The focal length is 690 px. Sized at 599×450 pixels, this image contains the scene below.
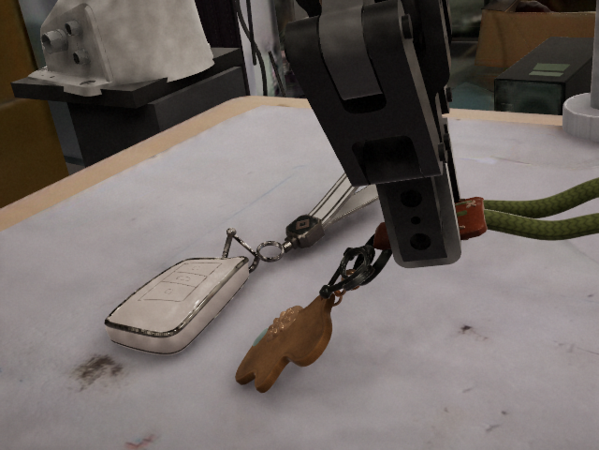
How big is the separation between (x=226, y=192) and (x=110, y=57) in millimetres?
318

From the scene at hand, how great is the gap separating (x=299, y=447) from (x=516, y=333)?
0.335 feet

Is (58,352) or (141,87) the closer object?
(58,352)

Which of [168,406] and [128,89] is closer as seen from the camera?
[168,406]

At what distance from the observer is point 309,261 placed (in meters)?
0.354

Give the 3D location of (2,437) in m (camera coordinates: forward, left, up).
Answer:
(0.262, 0.113, -0.081)

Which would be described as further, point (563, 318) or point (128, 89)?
point (128, 89)

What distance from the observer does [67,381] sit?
28.9 centimetres

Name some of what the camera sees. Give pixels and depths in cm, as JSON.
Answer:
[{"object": "white car key fob", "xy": [170, 316], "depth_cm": 29.6}, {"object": "green cord keychain", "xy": [268, 352], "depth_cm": 26.3}]

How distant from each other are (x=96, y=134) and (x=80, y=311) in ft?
1.508

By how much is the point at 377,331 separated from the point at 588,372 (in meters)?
0.083

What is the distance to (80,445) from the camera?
9.95 inches

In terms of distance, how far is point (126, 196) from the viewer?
1.532 ft

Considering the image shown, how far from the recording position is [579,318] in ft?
0.926

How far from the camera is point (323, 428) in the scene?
244mm

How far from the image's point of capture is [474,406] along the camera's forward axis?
0.245 meters

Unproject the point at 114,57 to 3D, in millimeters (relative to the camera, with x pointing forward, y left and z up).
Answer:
(694, 186, 168)

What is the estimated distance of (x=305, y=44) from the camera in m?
0.143
